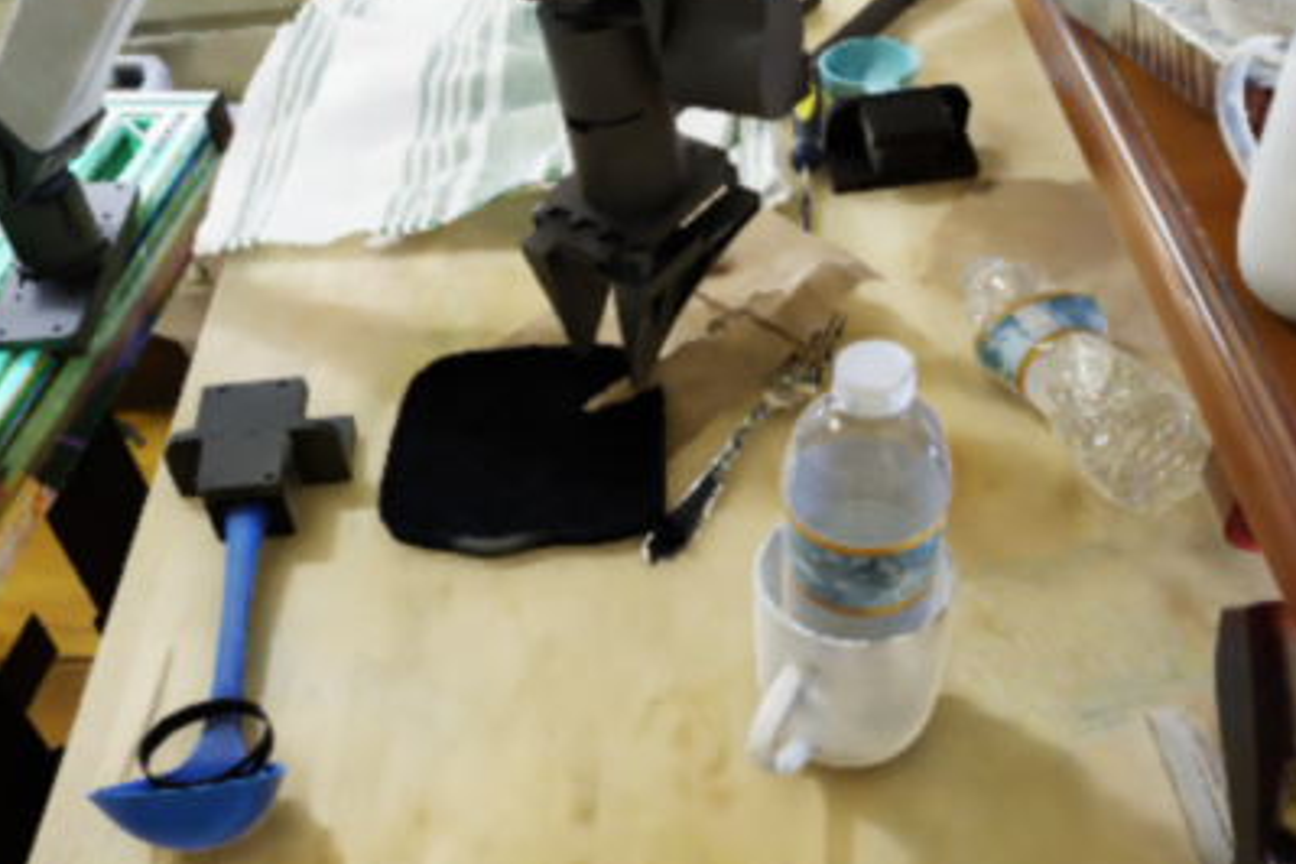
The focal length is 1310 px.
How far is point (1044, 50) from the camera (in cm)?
74.3
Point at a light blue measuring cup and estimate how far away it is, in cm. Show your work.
Pixel: (855, 76)
Edges: (821, 121), (970, 101)
Apparent span = sqrt((970 - 821)^2 + (121 - 101)^2) = 150 px
Physical span: about 10.2 cm
Depth = focal length * physical span / apparent span = 1310 * 10.2 / 150 = 89.1 cm
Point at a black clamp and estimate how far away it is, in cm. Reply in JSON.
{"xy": [1271, 839], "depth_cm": 48.5}
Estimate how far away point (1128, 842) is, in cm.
55.9
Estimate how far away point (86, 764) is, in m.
0.636
